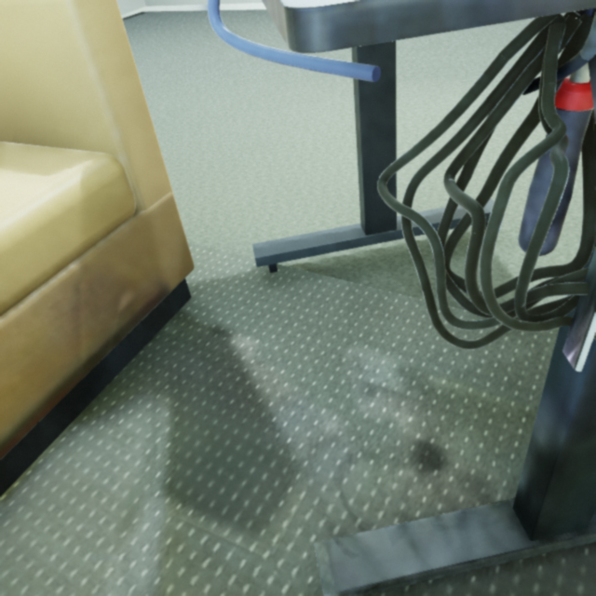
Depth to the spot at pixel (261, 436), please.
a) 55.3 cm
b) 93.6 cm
b) 93.6 cm
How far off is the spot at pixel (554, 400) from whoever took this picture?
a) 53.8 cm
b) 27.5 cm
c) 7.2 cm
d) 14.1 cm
a) 53.8 cm
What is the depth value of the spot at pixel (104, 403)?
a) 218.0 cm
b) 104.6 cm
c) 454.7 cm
b) 104.6 cm
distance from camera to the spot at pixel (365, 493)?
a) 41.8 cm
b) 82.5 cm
b) 82.5 cm
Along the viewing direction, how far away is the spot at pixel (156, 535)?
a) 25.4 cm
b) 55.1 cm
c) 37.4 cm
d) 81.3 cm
d) 81.3 cm
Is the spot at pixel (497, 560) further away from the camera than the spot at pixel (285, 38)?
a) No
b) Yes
b) Yes
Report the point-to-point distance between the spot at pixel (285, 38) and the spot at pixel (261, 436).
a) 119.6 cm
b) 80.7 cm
b) 80.7 cm
